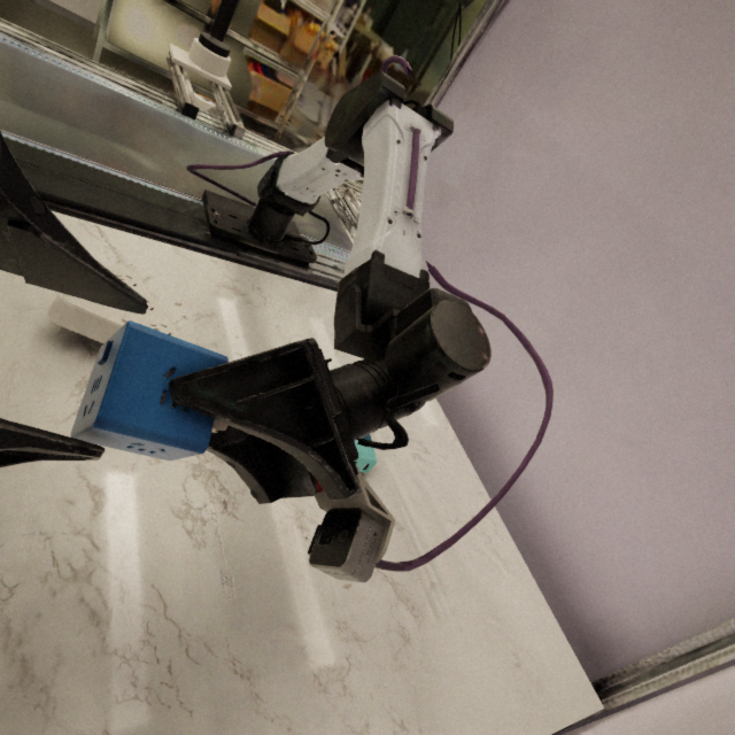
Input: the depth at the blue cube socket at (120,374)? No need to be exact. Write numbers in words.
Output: twenty-six centimetres
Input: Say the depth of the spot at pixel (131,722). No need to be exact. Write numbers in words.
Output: thirty-four centimetres
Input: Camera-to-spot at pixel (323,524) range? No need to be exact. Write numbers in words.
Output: thirty-six centimetres
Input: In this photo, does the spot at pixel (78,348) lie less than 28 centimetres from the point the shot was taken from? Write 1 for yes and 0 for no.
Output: 0
